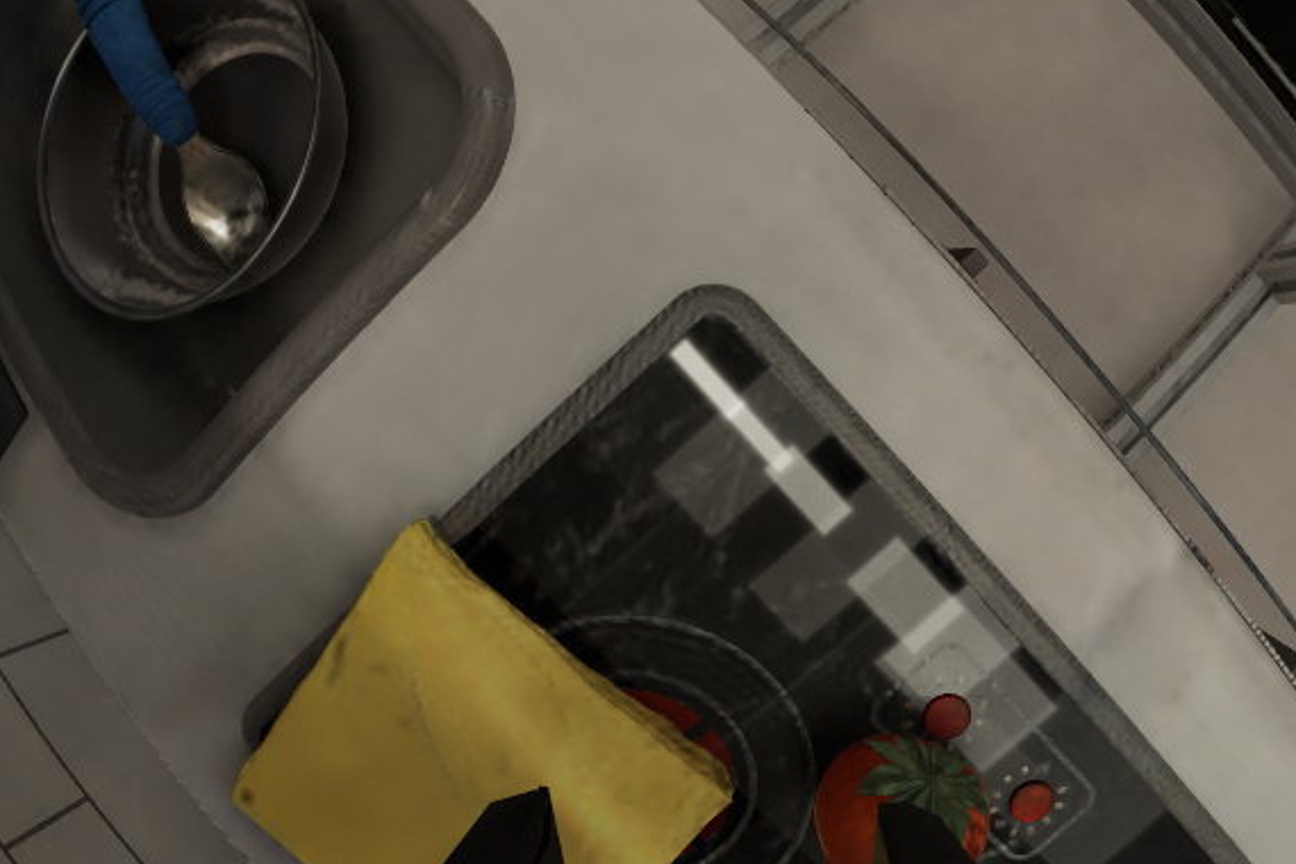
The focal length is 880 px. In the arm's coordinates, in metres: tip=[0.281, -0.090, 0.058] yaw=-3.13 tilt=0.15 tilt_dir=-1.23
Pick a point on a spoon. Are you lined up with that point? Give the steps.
Spoon: at (233, 198)
Where the gripper would land: (730, 702)
Gap right in the image ≈ -0.169 m
Gap up in the image ≈ 0.138 m
Image right, in the arm's axes = (cos(yaw), sin(yaw)) = (cos(-3.13), sin(-3.13)) = (-1.000, -0.012)
Image up, in the arm's axes = (-sin(yaw), cos(yaw)) = (0.012, -1.000)
Move = gap right · image right + gap up · image up = -0.169 · (-1.000, -0.012) + 0.138 · (0.012, -1.000) = (0.171, -0.136) m
New position = tip + move = (0.281, -0.090) + (0.171, -0.136) = (0.452, -0.226) m
Length of the move = √(0.171² + (-0.136)²) = 0.218 m
Lined up (within 0.02 m)? 0.218 ≥ 0.02, so no
